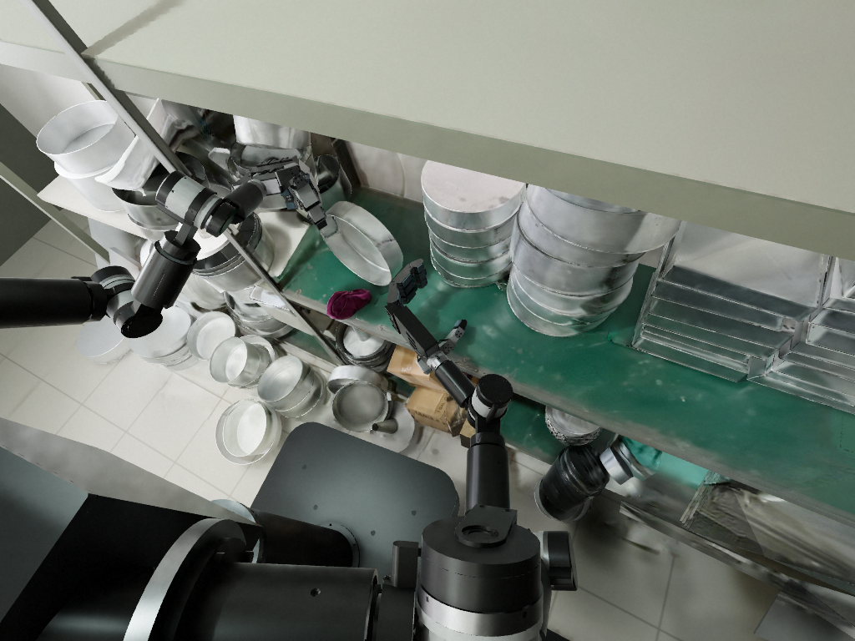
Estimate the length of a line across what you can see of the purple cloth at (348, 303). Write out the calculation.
Physical size ~ 11.9 cm
Edge pixels: (326, 307), (370, 301)
Size in pixels = sqrt((370 - 326)**2 + (307 - 301)**2) = 44 px
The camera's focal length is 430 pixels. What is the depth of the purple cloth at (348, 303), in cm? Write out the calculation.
Depth = focal length * physical size / size in pixels = 430 * 11.9 / 44 = 116.3 cm
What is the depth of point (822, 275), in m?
0.767
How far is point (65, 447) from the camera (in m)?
0.480
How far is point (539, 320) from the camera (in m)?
1.033
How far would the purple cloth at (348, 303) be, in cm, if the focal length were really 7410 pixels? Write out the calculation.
Depth = focal length * physical size / size in pixels = 7410 * 11.9 / 44 = 2004.1 cm
